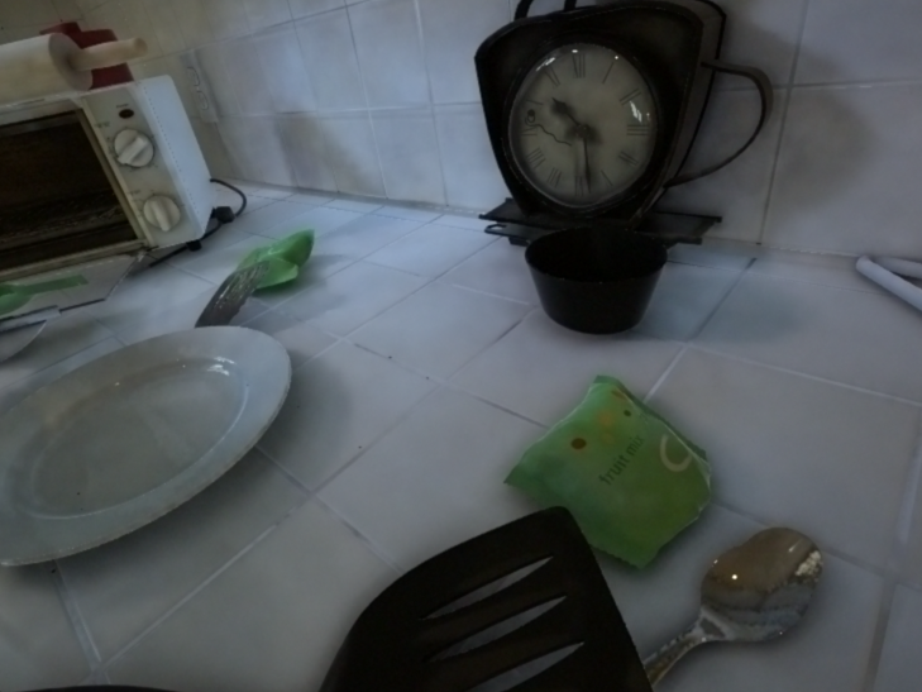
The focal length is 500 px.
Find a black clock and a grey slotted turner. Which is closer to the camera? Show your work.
Black clock: pixel (605, 129), depth: about 37.6 cm
Grey slotted turner: pixel (215, 316), depth: about 44.8 cm
Comparison: 37.6 < 44.8
Answer: black clock
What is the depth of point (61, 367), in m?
0.45
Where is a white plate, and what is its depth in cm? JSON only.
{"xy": [185, 392], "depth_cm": 36.0}
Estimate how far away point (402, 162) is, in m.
0.63
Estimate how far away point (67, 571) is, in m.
0.25
